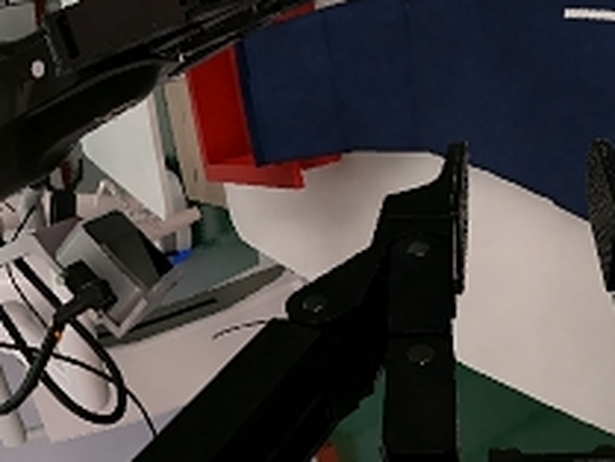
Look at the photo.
Of the pair pixel (x=607, y=310) and pixel (x=401, y=201), the one farther out is pixel (x=607, y=310).
The estimated depth of pixel (x=169, y=339) from the camera is 200.6 centimeters.
Measured from the camera, the closer of pixel (x=172, y=39) and pixel (x=275, y=80) is pixel (x=172, y=39).
The z-distance from the camera to pixel (x=54, y=331) is 26.6 centimeters.
